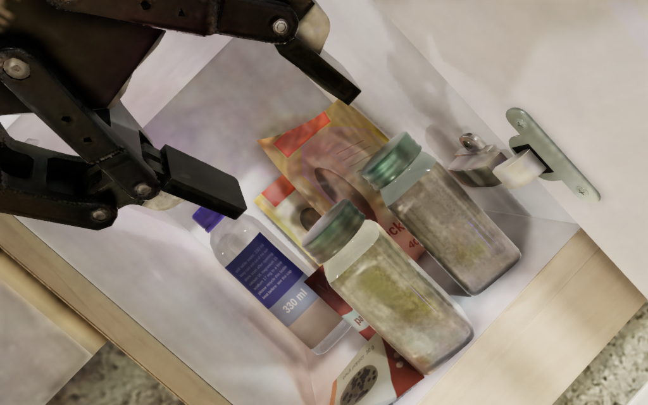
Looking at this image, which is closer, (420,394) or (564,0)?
(564,0)

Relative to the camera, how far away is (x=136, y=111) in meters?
0.447

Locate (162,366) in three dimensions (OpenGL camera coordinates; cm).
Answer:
(-9.0, -9.2, -25.4)

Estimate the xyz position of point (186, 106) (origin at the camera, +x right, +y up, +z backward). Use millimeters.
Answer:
(-154, 108, -511)

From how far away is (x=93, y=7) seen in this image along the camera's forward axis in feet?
0.372

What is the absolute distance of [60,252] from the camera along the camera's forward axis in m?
0.248

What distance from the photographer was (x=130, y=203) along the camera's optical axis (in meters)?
0.173

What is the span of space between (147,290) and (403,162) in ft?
0.613

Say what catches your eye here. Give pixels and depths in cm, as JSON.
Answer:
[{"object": "jar", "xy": [428, 328], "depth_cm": 27.8}]

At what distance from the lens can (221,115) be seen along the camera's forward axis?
20.34 inches

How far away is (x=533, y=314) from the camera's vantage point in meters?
0.280

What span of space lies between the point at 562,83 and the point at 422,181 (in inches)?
4.62

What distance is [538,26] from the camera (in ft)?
0.576

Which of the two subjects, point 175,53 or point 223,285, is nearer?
point 175,53

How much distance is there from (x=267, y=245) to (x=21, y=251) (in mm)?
213

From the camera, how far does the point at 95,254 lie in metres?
0.280

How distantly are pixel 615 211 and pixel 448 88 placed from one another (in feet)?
0.367

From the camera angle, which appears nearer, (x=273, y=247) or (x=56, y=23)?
(x=56, y=23)
